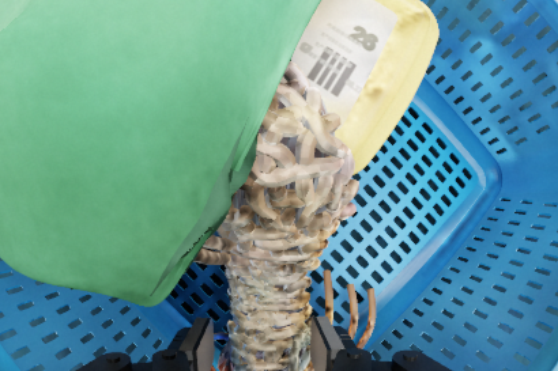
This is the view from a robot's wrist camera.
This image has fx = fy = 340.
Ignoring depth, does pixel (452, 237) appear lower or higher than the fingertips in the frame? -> higher
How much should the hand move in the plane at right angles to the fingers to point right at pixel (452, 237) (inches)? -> right 4.1 in / up 1.6 in
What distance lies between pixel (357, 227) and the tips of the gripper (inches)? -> 3.0 in
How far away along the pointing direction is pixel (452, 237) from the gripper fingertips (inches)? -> 1.1 in
